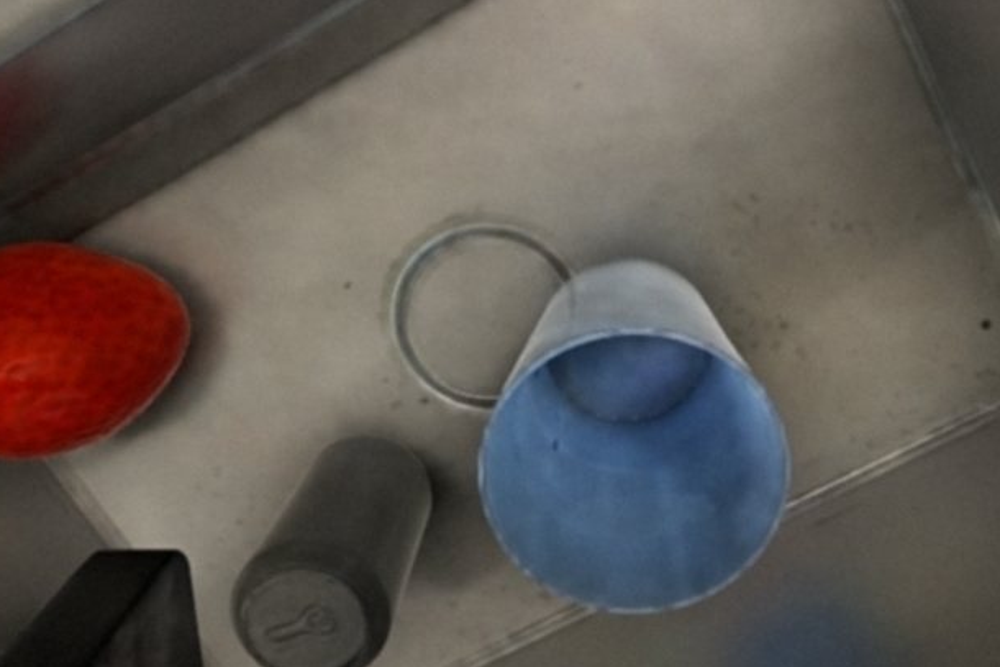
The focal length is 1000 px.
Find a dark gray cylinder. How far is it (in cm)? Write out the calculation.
Pixel: (340, 549)
Edges: (275, 519), (399, 600)
Size in the image = sqrt((399 - 275)**2 + (600 - 519)**2) = 148 px
Real size ~ 2.8 cm
Depth = focal length * real size / size in the image = 1000 * 2.8 / 148 = 18.9 cm
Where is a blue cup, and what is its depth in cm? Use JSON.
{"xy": [686, 462], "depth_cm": 19.5}
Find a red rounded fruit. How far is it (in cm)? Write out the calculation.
Pixel: (68, 361)
Edges: (72, 245), (72, 450)
Size in the image = 450 - 245 = 205 px
Real size ~ 4.0 cm
Depth = focal length * real size / size in the image = 1000 * 4.0 / 205 = 19.5 cm
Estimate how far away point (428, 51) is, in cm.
19.9
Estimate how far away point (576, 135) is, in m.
0.203
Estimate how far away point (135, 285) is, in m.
0.196
